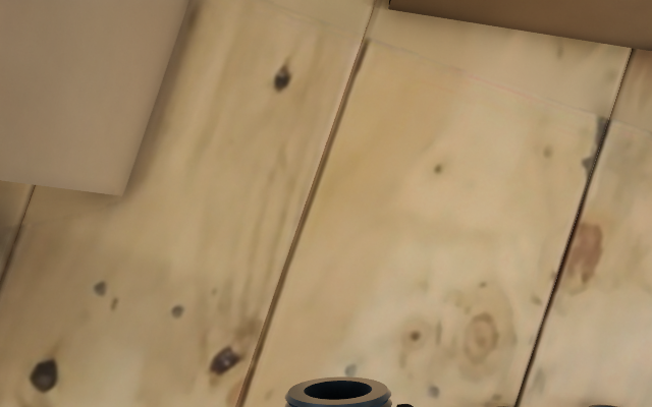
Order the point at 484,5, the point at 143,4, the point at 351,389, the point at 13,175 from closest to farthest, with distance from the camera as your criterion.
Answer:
the point at 351,389 < the point at 13,175 < the point at 143,4 < the point at 484,5

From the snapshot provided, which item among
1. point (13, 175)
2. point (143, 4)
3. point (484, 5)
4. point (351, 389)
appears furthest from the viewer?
point (484, 5)

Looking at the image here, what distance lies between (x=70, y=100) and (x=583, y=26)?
0.174m

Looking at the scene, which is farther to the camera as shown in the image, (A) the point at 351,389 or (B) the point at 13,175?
(B) the point at 13,175

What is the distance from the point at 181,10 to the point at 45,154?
0.083 meters

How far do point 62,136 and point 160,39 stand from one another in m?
0.058

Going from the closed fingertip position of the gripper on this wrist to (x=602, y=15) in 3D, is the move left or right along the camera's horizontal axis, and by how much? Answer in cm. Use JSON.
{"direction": "right", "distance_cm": 9.2}

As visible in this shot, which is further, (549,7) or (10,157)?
(549,7)

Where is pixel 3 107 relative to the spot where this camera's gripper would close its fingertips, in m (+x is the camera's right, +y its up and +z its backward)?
(-0.076, 0.068, -0.012)

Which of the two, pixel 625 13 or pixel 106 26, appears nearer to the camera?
pixel 106 26

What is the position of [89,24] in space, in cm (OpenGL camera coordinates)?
(-6.4, 4.8, -13.9)

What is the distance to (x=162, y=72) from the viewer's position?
19.3cm

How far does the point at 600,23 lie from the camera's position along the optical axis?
0.184 m

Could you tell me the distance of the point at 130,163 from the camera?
191mm

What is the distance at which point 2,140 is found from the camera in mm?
120

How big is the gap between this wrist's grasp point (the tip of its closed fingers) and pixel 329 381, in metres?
0.010

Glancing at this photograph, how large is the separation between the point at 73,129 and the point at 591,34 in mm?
183

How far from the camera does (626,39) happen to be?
194mm

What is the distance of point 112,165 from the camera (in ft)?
0.583

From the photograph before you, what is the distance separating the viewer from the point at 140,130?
0.624 ft

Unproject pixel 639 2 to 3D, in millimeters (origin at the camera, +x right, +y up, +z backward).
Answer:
(99, 64, -164)

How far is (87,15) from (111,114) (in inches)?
1.45

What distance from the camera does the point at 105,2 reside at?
14.2 centimetres

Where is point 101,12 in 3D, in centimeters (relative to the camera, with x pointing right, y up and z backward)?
(-6.2, 5.3, -14.2)

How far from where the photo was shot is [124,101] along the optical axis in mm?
172
